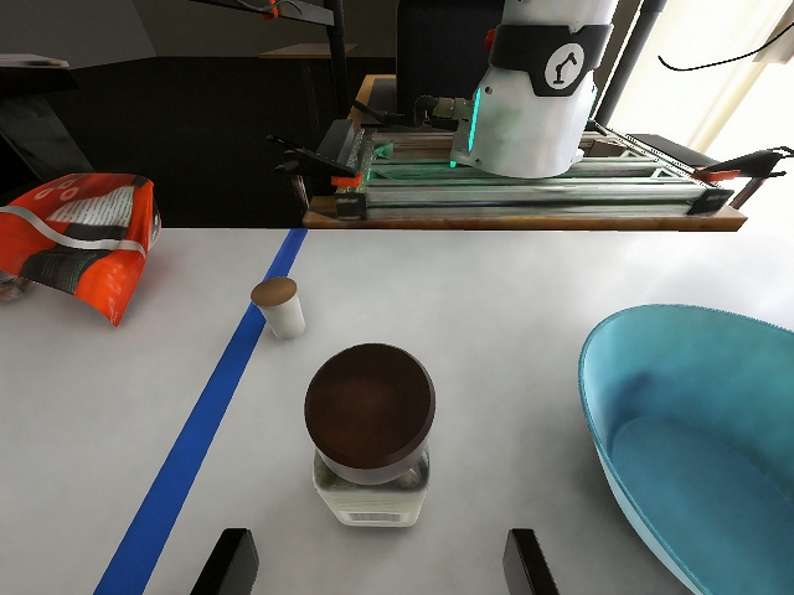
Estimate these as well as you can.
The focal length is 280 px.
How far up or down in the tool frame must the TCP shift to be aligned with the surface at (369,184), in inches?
It's 4.4 inches up.
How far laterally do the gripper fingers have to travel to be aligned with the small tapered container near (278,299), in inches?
Just about 3.3 inches left.
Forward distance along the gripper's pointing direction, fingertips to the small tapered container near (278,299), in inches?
5.1 inches forward.
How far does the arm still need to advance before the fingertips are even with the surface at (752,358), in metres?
0.081 metres along the approach axis.
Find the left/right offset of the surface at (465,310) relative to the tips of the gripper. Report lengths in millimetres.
Probably 71 millimetres right.
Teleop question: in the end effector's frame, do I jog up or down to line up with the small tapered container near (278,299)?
You'd move up.
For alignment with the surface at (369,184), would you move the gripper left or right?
Left, judging by the image.
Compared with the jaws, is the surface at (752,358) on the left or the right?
Easy: right.
